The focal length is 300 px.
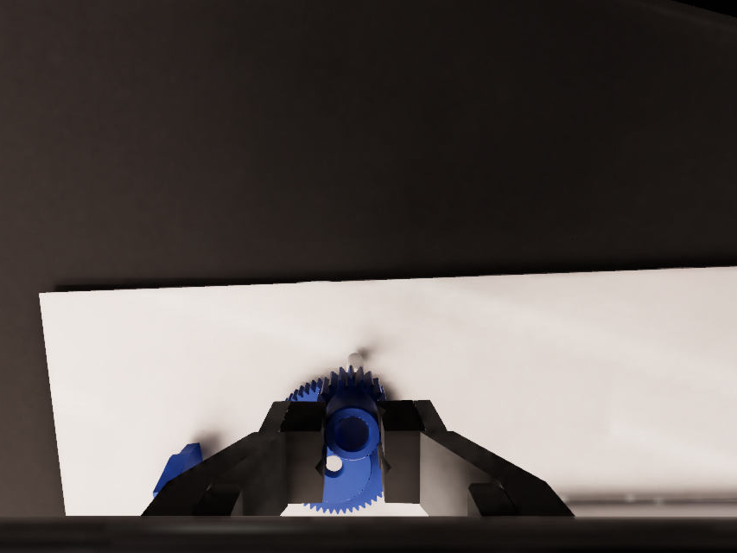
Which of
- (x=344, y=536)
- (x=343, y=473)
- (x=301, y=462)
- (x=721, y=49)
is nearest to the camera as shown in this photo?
(x=344, y=536)

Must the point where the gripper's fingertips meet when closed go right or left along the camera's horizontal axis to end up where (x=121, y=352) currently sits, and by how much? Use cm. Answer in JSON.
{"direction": "left", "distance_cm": 11.7}

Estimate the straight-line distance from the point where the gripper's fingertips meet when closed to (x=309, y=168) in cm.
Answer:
11.2

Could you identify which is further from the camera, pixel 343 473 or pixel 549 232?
pixel 549 232

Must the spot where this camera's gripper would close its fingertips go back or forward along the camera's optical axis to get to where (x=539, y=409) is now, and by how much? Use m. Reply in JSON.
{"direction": "forward", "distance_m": 0.064}

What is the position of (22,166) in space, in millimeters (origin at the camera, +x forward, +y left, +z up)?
(135, 172, 55)

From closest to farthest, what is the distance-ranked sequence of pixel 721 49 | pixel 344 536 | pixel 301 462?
pixel 344 536, pixel 301 462, pixel 721 49

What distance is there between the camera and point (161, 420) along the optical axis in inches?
5.60

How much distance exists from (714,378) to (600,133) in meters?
0.125

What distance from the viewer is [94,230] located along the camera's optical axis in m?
0.139

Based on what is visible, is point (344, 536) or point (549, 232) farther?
point (549, 232)

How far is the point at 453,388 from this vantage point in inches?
5.87

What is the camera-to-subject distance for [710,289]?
152 millimetres

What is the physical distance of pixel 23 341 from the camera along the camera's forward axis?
14.1cm

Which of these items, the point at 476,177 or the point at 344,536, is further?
the point at 476,177

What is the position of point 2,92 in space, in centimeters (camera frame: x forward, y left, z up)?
(13.1, 17.9, 9.0)

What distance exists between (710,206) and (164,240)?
10.22 inches

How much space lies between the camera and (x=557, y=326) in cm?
14.9

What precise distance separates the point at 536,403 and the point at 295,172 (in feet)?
0.524

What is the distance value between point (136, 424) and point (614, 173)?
261 millimetres

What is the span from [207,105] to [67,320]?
12.5 cm

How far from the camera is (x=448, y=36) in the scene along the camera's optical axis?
0.142 meters

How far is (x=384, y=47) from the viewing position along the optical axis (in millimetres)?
141

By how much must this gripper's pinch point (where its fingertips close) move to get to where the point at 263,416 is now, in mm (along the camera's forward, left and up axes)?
(57, 47, -26)

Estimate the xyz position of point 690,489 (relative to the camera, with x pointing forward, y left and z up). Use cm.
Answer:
(16.0, -15.2, -10.2)

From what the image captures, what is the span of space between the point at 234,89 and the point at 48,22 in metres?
0.094

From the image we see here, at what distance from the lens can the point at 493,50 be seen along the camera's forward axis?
0.144 m
